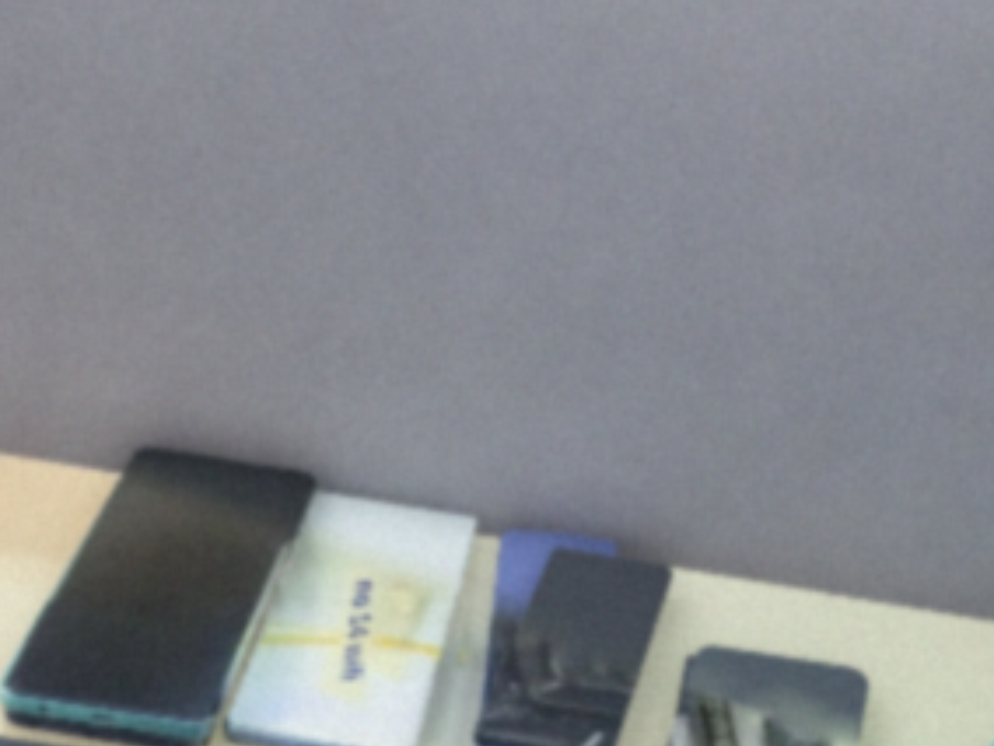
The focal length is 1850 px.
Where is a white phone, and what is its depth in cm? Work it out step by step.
Pixel: (348, 562)
Edge pixels: (269, 608), (441, 654)
Size in pixels = √((441 − 269)² + (654 − 608)²) = 178 px
Actual size ≈ 7.3 cm
Depth = focal length × actual size ÷ size in pixels = 1850 × 7.3 ÷ 178 = 75.9 cm
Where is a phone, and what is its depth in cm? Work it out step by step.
Pixel: (134, 737)
Edge pixels: (10, 722), (209, 745)
Size in pixels = √((209 − 10)² + (745 − 722)²) = 200 px
Actual size ≈ 7.4 cm
Depth = focal length × actual size ÷ size in pixels = 1850 × 7.4 ÷ 200 = 68.5 cm
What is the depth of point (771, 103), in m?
0.701
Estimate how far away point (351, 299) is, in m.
0.765
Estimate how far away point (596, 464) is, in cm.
80.3
